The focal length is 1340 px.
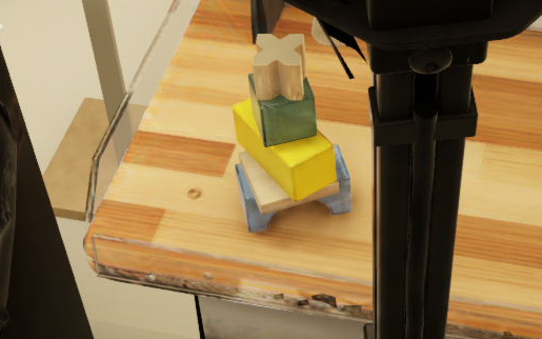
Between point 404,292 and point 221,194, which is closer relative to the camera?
point 404,292

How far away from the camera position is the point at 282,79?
0.690 metres

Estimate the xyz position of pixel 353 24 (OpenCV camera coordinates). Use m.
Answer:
(0.016, -0.029, 0.268)

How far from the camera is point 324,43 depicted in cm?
65.3

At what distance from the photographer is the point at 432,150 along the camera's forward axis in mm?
308

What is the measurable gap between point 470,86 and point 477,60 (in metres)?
0.015

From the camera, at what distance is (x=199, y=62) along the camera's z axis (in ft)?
2.857

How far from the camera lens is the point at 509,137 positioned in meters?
0.802

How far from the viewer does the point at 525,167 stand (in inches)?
30.84

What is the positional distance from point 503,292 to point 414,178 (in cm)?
41.4

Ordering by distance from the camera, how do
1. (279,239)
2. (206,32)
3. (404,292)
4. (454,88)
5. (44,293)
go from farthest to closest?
(44,293)
(206,32)
(279,239)
(404,292)
(454,88)

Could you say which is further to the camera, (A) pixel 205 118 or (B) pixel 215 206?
(A) pixel 205 118

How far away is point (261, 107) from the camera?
0.695 m

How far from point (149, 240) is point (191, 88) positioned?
12.8cm

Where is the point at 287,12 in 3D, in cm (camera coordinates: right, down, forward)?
(1.1, -10.6, 90.0)

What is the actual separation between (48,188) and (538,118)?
0.833 meters

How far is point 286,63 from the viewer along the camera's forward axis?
67.9 cm
